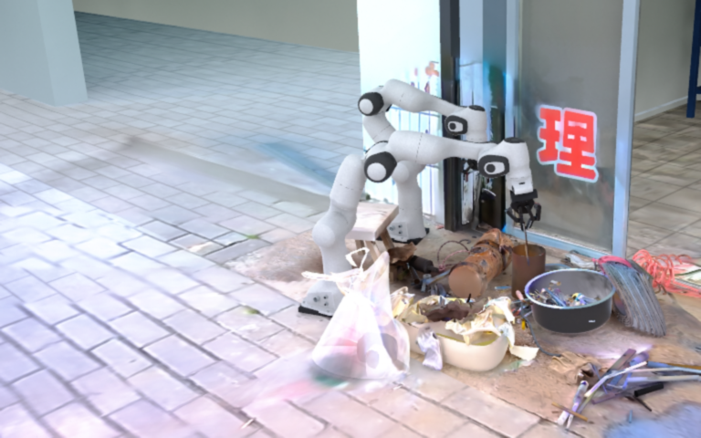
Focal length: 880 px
Can you tell how far the coiled red hose @ <653, 267> is from the camera? Answer in feet.
11.6 feet.

What distance is the dark brown rag @ <458, 307> from the camera at? Answer in feet.
9.9 feet.

Work out how far the rusty orange pump @ <476, 269> is from the camera's viewpoint. Answer in feet.
11.1 feet.

Can you tell how far the grey cable coil @ <635, 307> is from the camera? Answer in feet.
10.1 feet.

how far is it the clear plastic bag @ <358, 354> to the coiled red hose @ <653, 267>
Answer in feet.
4.3 feet.

Of the two, the point at <624, 218> and the point at <495, 353>, which is closest to the camera?
The point at <495, 353>.

Checking: how far is the point at <618, 236> from my camera right now? Answer in feet.
12.2 feet.

Could you estimate how far the clear plastic bag @ <358, 354> is from the camera? Answer in feet.
9.8 feet.

